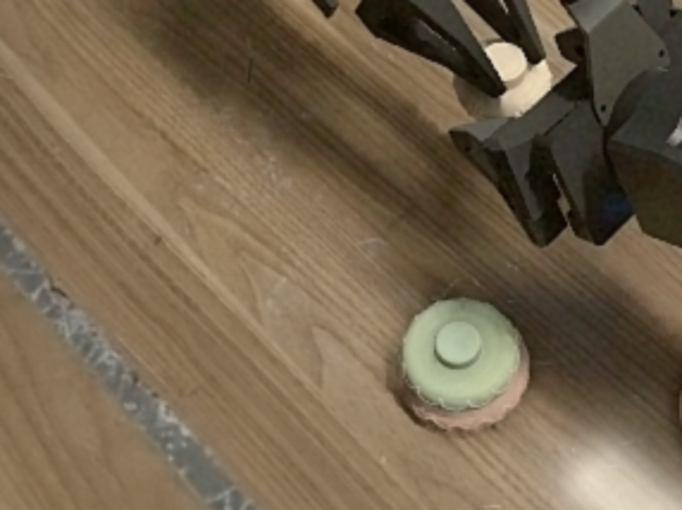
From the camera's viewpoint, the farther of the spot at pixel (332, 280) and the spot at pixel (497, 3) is the spot at pixel (332, 280).
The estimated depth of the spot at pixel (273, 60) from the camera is 74 centimetres.
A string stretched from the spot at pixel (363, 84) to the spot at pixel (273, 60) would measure 7 centimetres.
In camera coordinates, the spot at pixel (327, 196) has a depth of 69 centimetres.
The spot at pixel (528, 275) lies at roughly 64 centimetres from the camera.
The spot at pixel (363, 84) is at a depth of 72 centimetres.
